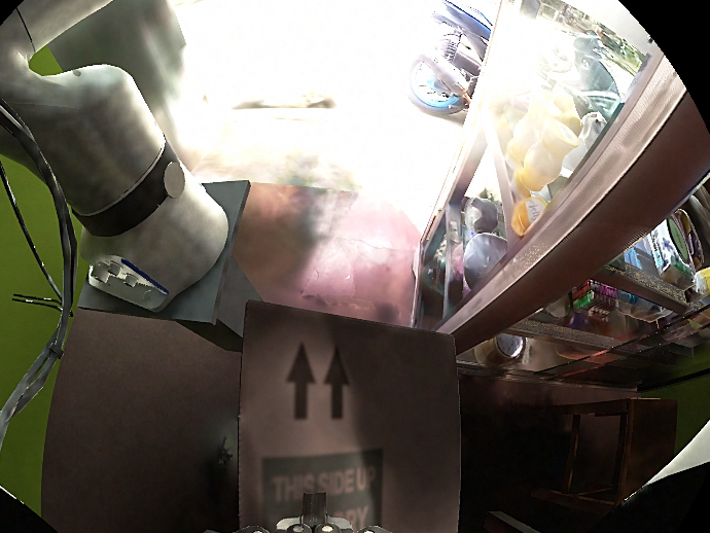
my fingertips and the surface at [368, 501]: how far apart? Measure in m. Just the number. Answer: 0.046
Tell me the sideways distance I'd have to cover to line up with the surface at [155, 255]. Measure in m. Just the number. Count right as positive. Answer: -0.158
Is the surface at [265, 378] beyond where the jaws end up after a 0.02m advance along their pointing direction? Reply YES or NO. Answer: NO.
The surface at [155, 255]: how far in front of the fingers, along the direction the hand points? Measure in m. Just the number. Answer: 0.080
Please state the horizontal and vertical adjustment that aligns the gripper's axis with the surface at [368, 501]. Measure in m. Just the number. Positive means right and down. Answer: (0.037, 0.013)
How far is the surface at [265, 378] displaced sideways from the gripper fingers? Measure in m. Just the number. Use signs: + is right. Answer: -0.029
